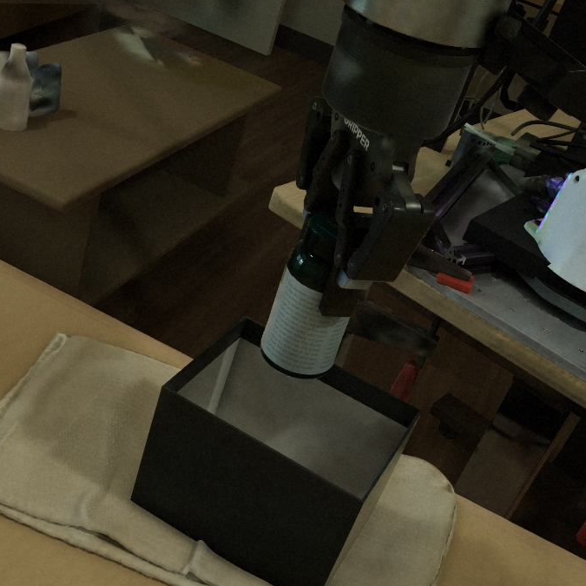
Q1. By what amount is the beige cloth near (70, 418) deeper than the bottle near (286, 338)? Reply in plain English.
A1. 108 millimeters.

Q2. Compared with the black box near (246, 467), is the surface at (283, 447) closer to the camera? Answer yes or no.
A2. No

Q3. What's the spatial distance between the beige cloth near (70, 418) and the bottle near (286, 338)? Reply in plain English.
A3. 211 millimeters

